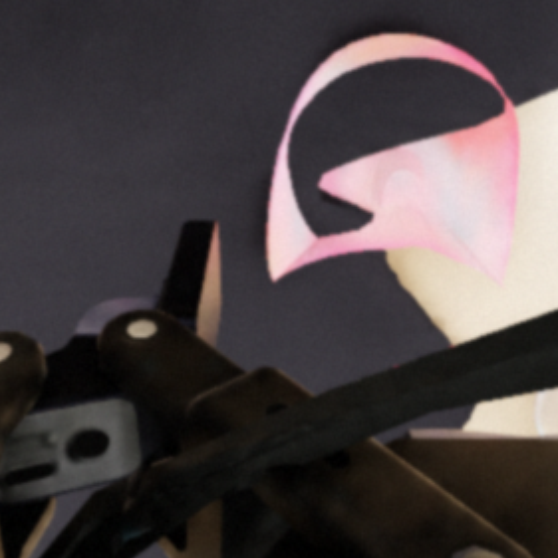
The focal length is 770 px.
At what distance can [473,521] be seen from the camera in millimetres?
75

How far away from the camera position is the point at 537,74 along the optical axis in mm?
182

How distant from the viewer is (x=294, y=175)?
20.5 centimetres

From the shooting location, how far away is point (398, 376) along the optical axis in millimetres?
73

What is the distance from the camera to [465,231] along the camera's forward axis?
0.225 m

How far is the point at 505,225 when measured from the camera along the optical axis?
8.55 inches

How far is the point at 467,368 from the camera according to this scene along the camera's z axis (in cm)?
6.9

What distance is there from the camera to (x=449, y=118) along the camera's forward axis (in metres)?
0.188
